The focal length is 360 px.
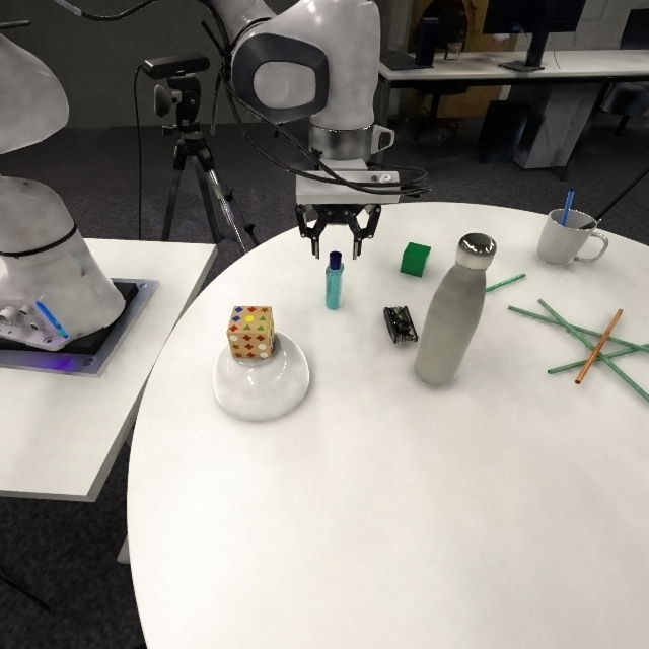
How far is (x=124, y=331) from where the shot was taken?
0.65 meters

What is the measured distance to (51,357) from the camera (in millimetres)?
606

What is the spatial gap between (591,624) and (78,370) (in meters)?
0.75

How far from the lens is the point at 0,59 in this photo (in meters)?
0.41

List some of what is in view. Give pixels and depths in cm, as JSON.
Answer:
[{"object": "patterned cube", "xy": [246, 333], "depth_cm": 47.4}, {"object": "white cup", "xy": [552, 244], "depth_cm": 77.3}, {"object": "white bowl", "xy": [261, 389], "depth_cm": 50.4}, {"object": "grey bottle", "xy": [448, 301], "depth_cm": 46.0}, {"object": "orange tube", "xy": [579, 377], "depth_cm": 55.4}]

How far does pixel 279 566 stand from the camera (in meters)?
0.40

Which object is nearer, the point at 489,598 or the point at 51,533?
the point at 489,598

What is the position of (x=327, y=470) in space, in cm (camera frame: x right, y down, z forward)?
(0.3, 19.6, 48.1)

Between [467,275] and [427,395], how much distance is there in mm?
216

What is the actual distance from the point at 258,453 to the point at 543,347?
1.702ft

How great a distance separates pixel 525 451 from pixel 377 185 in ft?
1.36

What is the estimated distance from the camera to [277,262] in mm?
818

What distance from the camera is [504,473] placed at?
47.8cm

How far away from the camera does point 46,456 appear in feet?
1.63

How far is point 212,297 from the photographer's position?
731 mm

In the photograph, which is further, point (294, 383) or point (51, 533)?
point (51, 533)

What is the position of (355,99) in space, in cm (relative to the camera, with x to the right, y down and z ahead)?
(3.7, -27.2, 43.3)

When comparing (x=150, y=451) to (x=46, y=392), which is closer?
(x=150, y=451)
